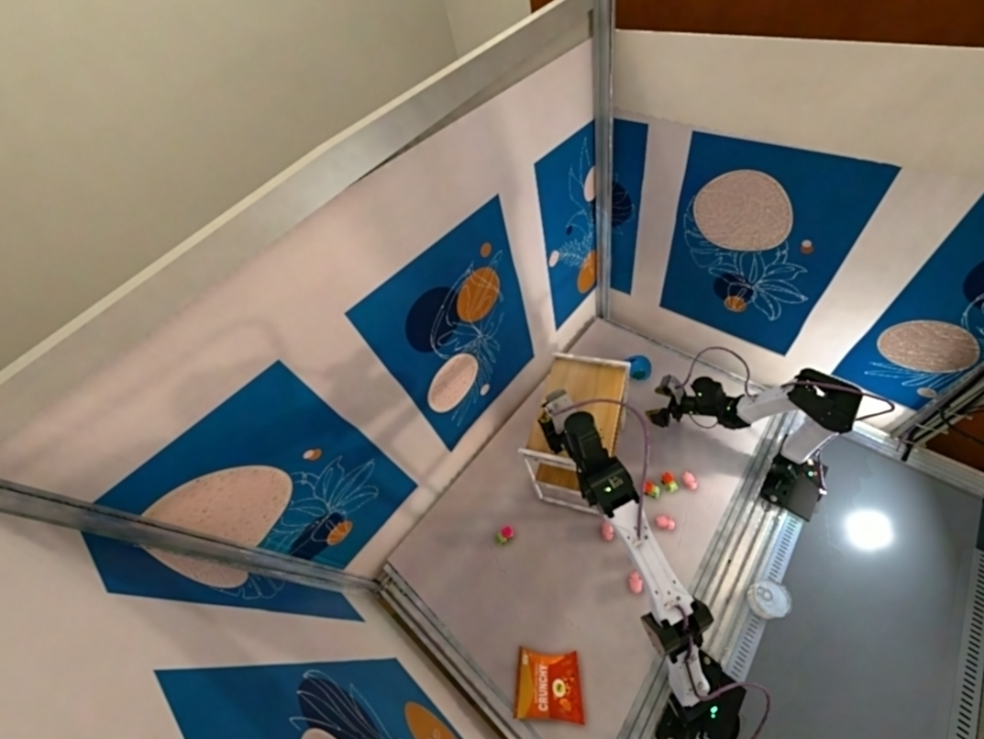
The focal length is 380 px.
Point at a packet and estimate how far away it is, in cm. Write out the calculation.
Pixel: (540, 684)
Edges: (516, 682), (580, 687)
Size in pixels = sqrt((580 - 516)**2 + (687 - 682)**2) = 64 px
Real size ~ 15.1 cm
Distance from the camera = focal length * real size / size in pixels = 380 * 15.1 / 64 = 89.7 cm
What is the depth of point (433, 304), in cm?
85.1
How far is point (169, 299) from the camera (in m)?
0.474
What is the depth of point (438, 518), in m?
1.174
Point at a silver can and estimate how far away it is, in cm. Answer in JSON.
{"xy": [770, 594], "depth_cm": 89.4}
